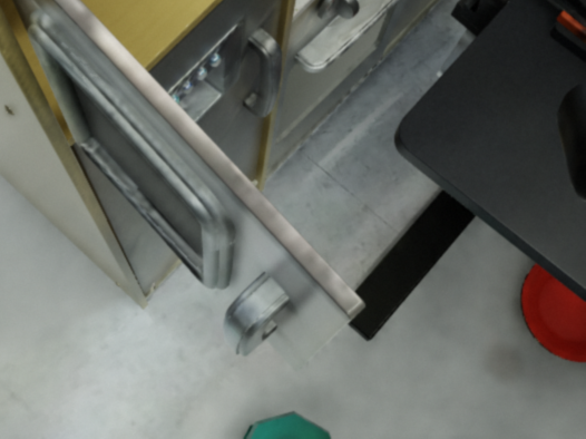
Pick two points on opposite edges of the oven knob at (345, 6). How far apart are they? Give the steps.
Real size: about 3.1 cm
Opposite edges: (329, 6), (358, 6)
Size in pixels = 358 - 329 = 29 px
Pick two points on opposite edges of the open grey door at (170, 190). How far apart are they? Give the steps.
Real size: about 21.8 cm
Opposite edges: (28, 39), (320, 349)
Size in pixels = sqrt((320 - 28)^2 + (349 - 39)^2) = 426 px
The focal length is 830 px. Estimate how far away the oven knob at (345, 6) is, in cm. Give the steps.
Depth = focal length * real size / size in pixels = 830 * 3.1 / 29 = 88.7 cm
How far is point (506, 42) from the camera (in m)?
0.681
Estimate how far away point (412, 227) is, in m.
1.333
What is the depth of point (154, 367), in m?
1.303
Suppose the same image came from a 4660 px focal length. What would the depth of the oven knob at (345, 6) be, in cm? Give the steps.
Depth = focal length * real size / size in pixels = 4660 * 3.1 / 29 = 498.1 cm
